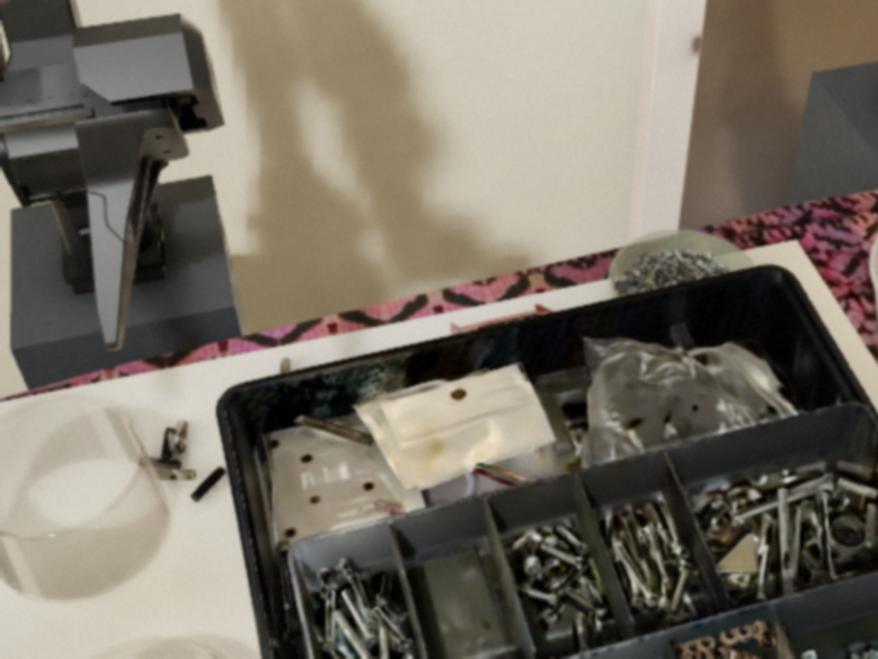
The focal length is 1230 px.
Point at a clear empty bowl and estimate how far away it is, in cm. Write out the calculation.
Position in the image: (65, 487)
Endpoints: (85, 393), (85, 600)
Size in the image = 600 − 393 = 207 px
Real size ≈ 10.6 cm
Distance = focal length × real size / size in the image = 1230 × 10.6 / 207 = 63.0 cm
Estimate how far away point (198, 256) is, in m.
0.835
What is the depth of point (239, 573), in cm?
64.0
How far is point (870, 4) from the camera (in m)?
1.447
